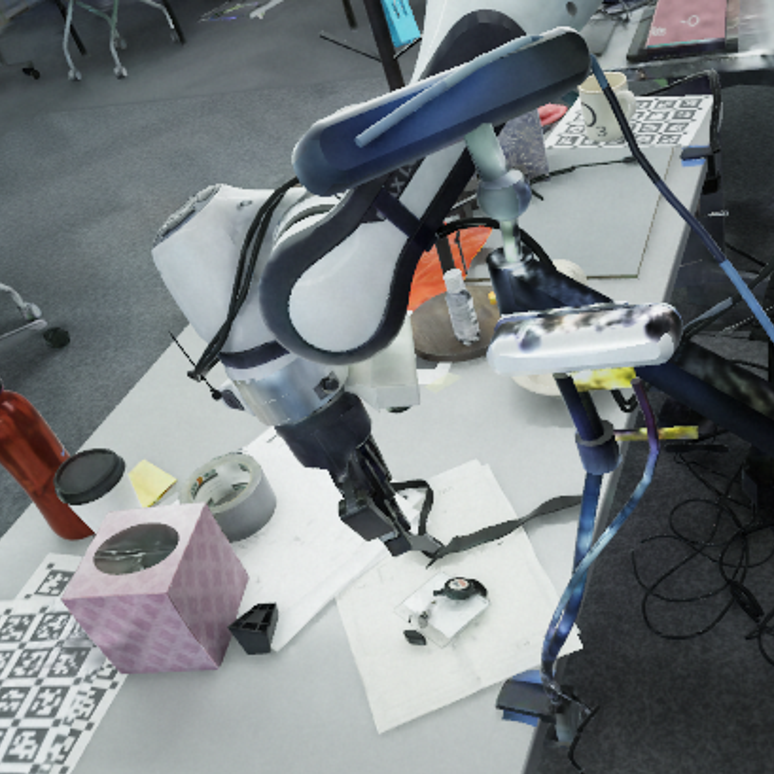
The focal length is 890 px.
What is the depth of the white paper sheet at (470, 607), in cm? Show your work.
True span ≈ 20.9 cm
Endpoints: (354, 657), (546, 575)
Span in the image = √((546 − 354)² + (657 − 575)²) = 209 px
Depth = focal length × true span ÷ span in the image = 890 × 20.9 ÷ 209 = 89.0 cm
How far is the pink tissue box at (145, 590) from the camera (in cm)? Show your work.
True span ≈ 18.7 cm
Endpoints: (60, 598), (247, 582)
Span in the image = √((247 − 60)² + (598 − 582)²) = 188 px
Depth = focal length × true span ÷ span in the image = 890 × 18.7 ÷ 188 = 88.5 cm
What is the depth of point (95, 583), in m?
0.85
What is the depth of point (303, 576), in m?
0.97
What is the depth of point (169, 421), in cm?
125.1
